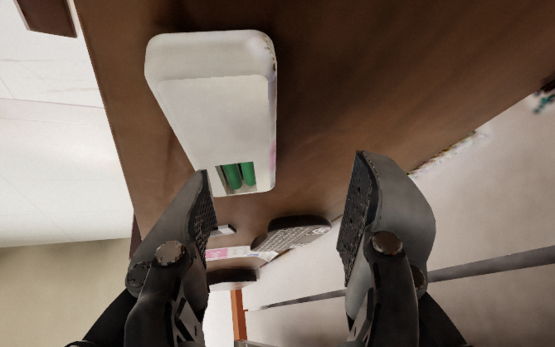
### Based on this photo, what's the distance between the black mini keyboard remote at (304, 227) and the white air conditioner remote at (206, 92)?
roughly 269 millimetres

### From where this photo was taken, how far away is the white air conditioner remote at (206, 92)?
roughly 117 millimetres

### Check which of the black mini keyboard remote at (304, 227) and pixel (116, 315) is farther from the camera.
the black mini keyboard remote at (304, 227)

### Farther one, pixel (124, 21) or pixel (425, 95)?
pixel (425, 95)

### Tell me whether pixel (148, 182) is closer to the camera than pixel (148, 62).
no

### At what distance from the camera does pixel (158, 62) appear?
roughly 106 millimetres

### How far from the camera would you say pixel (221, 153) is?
roughly 162 millimetres

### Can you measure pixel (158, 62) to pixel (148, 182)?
roughly 145 millimetres

